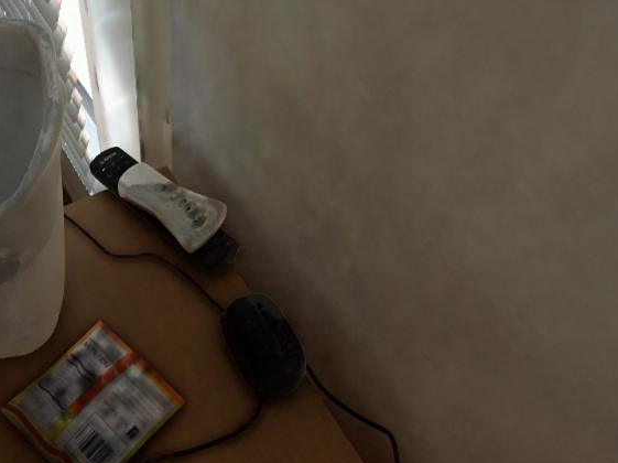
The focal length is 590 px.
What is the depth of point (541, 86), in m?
0.304
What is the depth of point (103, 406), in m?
0.552
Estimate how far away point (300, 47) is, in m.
0.472
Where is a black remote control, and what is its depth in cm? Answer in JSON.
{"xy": [116, 159], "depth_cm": 73.1}
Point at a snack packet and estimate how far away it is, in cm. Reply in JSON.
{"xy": [71, 416], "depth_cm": 54.7}
